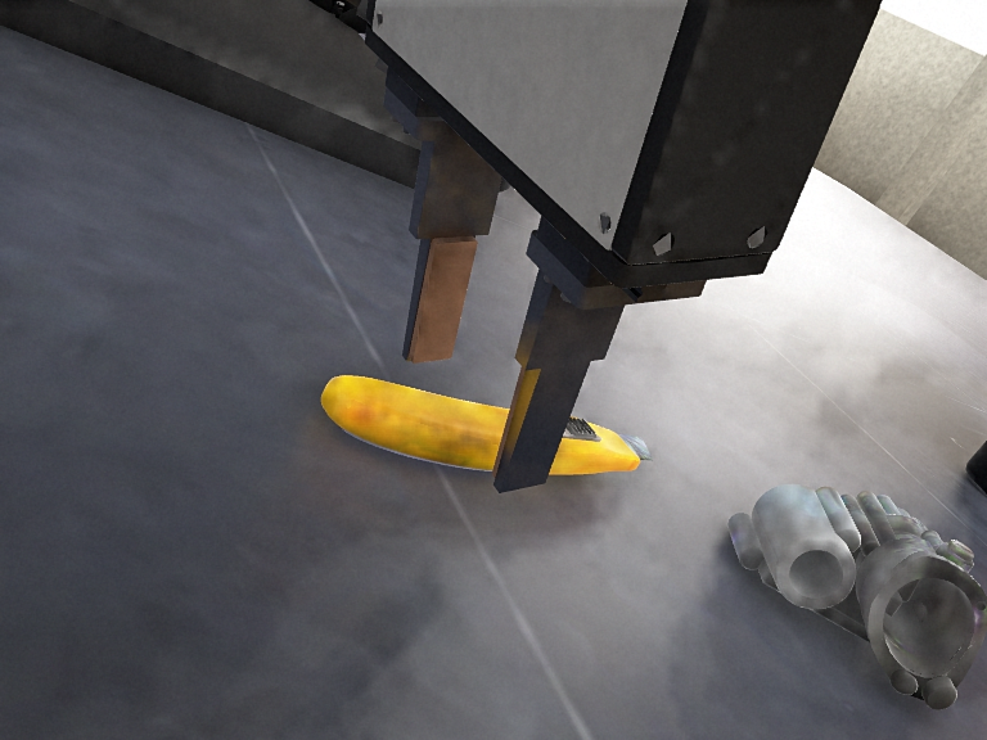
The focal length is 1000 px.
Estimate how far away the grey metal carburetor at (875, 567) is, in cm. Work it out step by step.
Real size ≈ 4.9 cm
Edges: (832, 621), (916, 519)
Size in the image = √((916 - 832)² + (621 - 519)²) = 132 px
Depth = focal length · real size / size in the image = 1000 · 4.9 / 132 = 37.1 cm
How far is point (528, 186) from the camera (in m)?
0.23
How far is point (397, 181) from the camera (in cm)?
56.5
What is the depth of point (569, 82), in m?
0.21
